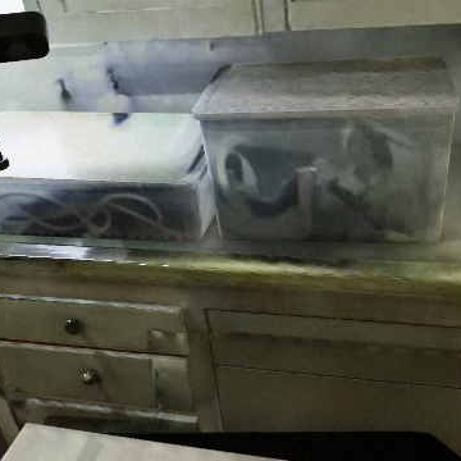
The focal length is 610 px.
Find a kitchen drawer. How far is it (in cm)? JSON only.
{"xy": [27, 320], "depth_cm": 123.3}
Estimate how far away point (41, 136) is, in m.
1.298
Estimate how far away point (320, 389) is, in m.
1.178
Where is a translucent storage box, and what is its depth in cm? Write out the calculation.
Pixel: (372, 168)
Edges: (211, 184), (446, 177)
Apparent span = √((446 - 211)² + (184 - 177)²) = 235 px
Physical span ≈ 39.6 cm
Depth = focal length × physical span / apparent span = 610 × 39.6 / 235 = 102.8 cm
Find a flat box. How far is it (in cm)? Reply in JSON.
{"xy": [67, 213], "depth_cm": 116.9}
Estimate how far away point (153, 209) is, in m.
1.118
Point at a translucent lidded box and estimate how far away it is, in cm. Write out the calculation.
Pixel: (420, 76)
Edges: (204, 90), (453, 84)
Apparent span = √((453 - 204)² + (90 - 84)²) = 249 px
Physical span ≈ 42.4 cm
Depth = focal length × physical span / apparent span = 610 × 42.4 / 249 = 103.9 cm
